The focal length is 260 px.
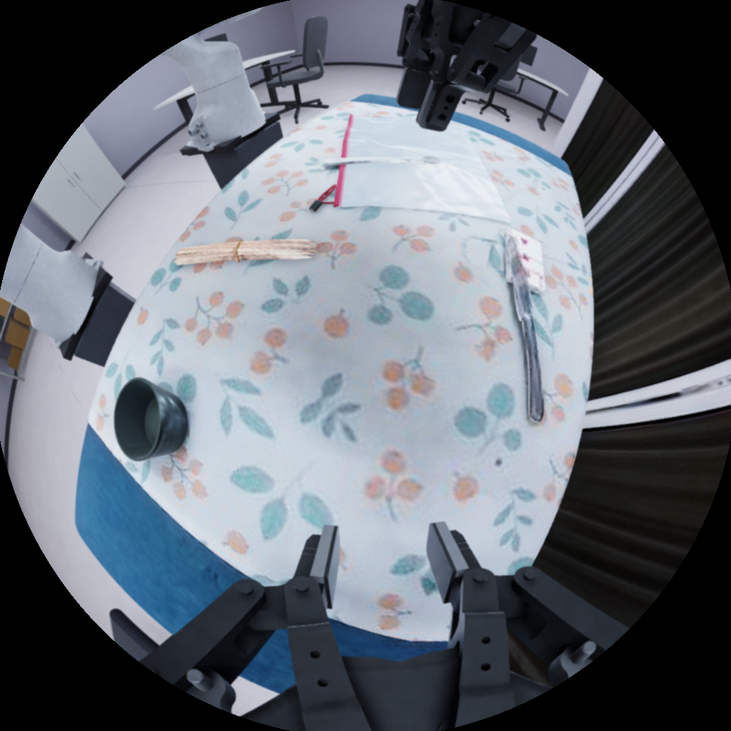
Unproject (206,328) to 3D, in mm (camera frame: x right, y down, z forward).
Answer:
(-171, -40, 238)

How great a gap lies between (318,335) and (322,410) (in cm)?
6.9

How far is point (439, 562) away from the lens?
0.08 m

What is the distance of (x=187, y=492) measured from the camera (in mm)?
194

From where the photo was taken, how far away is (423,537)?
0.19 meters

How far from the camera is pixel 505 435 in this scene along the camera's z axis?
20.9cm

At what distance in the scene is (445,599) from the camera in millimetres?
69

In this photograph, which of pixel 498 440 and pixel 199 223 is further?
pixel 199 223

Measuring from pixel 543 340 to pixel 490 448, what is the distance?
5.22 inches

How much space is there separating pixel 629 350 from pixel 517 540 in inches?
17.91

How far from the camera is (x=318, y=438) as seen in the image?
0.21 metres

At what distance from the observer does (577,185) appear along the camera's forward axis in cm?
50.5

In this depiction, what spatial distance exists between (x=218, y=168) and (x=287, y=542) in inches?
28.78

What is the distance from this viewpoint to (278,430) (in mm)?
212

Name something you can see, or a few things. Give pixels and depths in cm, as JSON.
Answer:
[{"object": "zip bag", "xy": [436, 183], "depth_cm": 29.2}, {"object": "long-handled spoon", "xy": [405, 160], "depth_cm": 29.4}, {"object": "dark cup", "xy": [150, 435], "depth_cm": 20.0}, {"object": "knife", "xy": [538, 405], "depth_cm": 20.3}]

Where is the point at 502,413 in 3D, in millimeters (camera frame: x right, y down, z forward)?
(128, 45, 214)

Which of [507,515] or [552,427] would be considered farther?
[552,427]

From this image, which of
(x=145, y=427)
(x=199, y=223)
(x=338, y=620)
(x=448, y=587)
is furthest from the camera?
(x=199, y=223)
